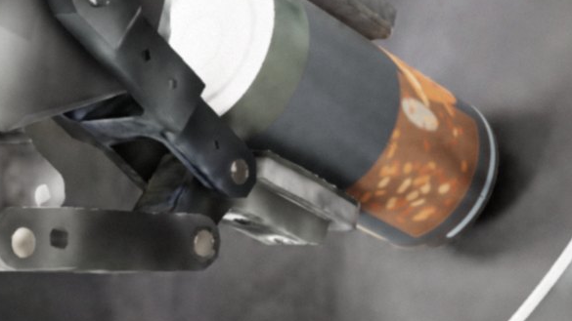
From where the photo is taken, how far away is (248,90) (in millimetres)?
364

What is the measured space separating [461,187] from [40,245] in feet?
0.427

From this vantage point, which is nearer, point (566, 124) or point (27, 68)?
point (27, 68)

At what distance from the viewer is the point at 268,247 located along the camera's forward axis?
1.594ft

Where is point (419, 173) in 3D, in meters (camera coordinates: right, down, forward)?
(0.032, 0.003, 0.406)

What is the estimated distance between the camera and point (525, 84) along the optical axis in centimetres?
44.6

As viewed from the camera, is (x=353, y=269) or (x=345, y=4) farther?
(x=353, y=269)

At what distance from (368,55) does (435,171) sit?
0.116 feet

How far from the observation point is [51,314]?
0.471 meters

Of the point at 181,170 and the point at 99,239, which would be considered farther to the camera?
the point at 181,170

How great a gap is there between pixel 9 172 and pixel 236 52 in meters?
0.067

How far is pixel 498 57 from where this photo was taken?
0.455 metres

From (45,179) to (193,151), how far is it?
37 mm

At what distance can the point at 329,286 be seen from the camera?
1.530ft

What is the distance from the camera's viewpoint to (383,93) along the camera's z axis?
393 millimetres

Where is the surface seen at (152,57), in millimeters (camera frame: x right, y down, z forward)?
(-26, -21, 340)

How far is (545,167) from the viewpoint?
43.3 cm

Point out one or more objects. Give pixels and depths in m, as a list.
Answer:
- cylindrical container (345, 107): 0.384 m
